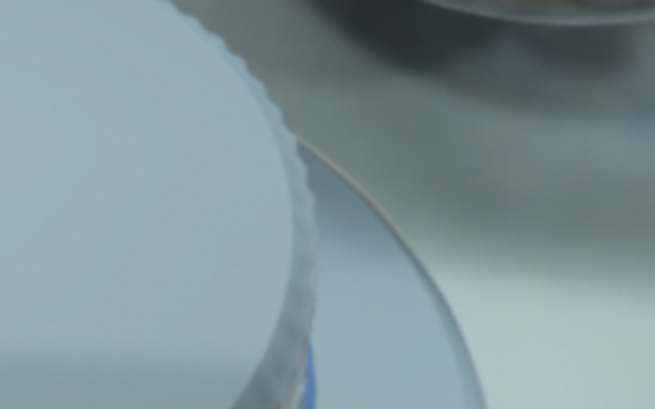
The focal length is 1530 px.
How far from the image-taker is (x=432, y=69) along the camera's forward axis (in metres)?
0.348

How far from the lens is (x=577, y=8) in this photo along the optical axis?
0.281 meters

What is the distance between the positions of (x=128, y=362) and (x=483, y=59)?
295 millimetres

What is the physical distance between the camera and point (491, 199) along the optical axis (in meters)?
0.334

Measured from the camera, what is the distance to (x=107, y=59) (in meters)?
0.068

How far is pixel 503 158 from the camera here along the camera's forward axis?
0.339 meters

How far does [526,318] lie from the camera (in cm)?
32.2

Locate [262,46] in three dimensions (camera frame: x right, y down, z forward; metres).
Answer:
(-0.015, -0.036, 0.347)

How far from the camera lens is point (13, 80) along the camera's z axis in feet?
0.221

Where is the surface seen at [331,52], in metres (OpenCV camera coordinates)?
(0.001, -0.035, 0.348)

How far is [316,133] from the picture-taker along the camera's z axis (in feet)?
1.107

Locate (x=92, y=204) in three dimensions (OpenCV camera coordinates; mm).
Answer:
(-10, 0, 65)

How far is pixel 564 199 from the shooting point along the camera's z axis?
0.336m
